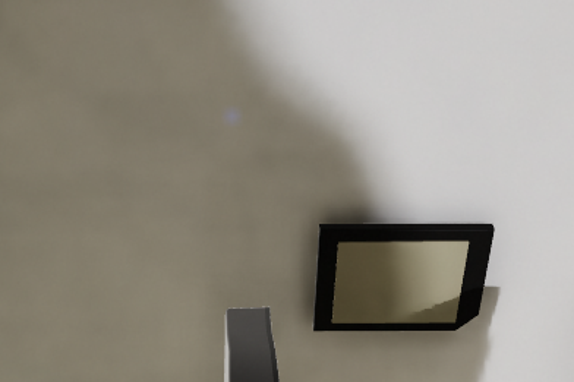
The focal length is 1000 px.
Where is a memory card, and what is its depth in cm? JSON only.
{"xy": [387, 297], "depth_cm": 18.9}
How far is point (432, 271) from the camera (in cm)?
18.6
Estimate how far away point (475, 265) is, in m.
0.19
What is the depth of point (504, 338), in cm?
20.0
